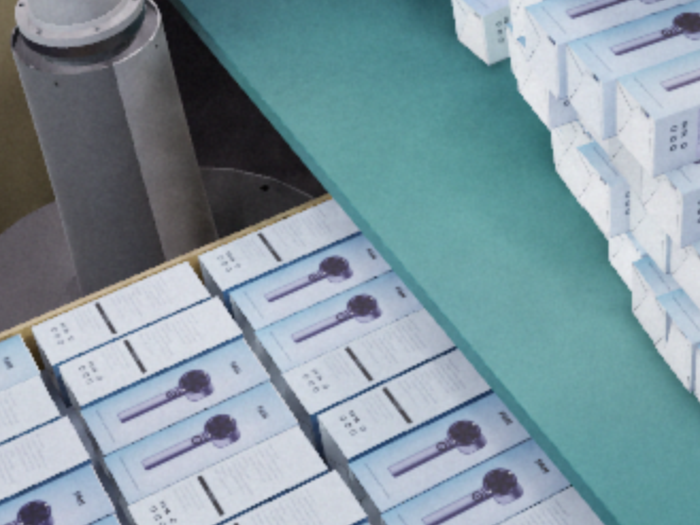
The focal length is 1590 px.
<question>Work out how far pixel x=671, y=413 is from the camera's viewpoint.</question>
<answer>Somewhere near 4.1 feet.</answer>
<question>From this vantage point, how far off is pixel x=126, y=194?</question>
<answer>That's 5.8 feet.</answer>
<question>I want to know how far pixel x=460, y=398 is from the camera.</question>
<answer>4.5 feet from the camera.</answer>
